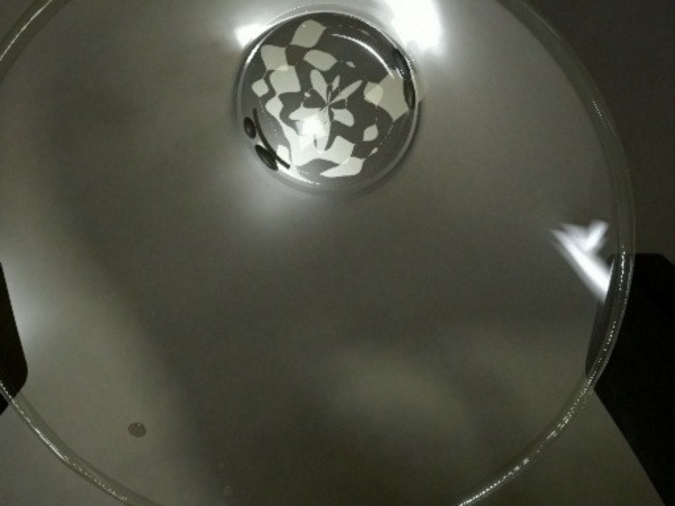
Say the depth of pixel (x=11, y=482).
27.4 cm
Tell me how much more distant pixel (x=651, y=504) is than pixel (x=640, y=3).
7.2 cm
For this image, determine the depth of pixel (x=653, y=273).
7.9 cm
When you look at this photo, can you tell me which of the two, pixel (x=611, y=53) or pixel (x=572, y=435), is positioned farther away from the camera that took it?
pixel (x=572, y=435)
